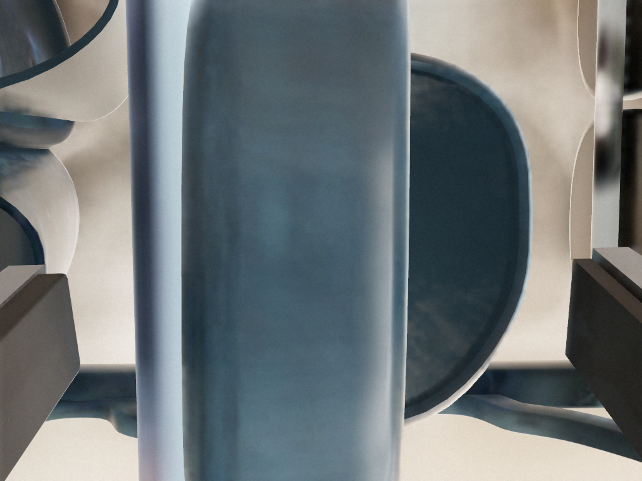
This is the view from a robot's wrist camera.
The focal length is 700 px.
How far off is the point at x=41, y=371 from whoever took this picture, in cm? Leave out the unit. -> 7.1
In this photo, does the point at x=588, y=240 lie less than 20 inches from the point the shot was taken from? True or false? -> True
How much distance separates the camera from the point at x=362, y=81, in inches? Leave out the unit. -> 2.9
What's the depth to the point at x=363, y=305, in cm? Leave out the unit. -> 7.2
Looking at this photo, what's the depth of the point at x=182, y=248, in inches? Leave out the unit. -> 2.9
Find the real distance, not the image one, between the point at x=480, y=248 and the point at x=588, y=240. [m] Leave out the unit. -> 0.120
